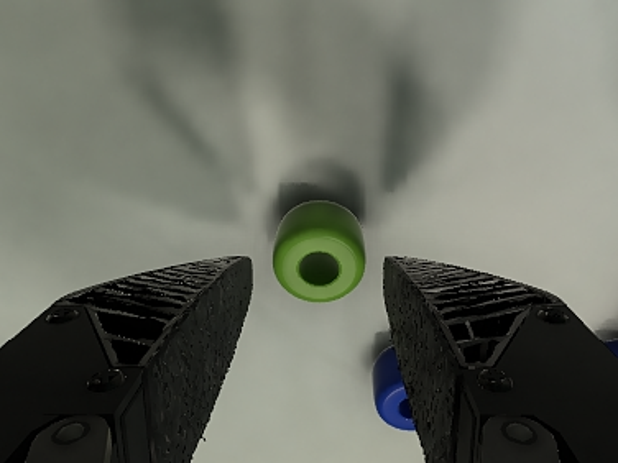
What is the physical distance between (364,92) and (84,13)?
3.00 inches

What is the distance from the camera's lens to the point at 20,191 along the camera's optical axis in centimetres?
15.6

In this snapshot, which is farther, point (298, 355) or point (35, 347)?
point (298, 355)

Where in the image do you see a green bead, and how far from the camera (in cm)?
(311,247), 13.9 cm

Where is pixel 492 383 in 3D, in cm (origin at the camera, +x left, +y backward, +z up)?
(-2.4, -6.5, -2.0)

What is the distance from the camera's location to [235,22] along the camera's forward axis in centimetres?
12.6

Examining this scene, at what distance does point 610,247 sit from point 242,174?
4.83 inches

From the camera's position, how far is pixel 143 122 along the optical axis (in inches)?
5.60

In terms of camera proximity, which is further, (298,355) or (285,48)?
(298,355)

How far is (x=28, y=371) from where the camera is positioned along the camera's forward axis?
0.237ft

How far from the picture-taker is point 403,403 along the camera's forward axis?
0.181m

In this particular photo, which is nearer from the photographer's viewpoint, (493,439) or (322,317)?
(493,439)

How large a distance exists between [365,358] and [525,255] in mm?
70

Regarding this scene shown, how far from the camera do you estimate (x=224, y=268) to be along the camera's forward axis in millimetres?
116

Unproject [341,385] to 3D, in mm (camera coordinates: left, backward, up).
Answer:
(-13, -196, -60)

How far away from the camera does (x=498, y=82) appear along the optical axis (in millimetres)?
132

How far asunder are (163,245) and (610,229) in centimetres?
14.6

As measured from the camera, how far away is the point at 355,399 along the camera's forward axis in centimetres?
20.0
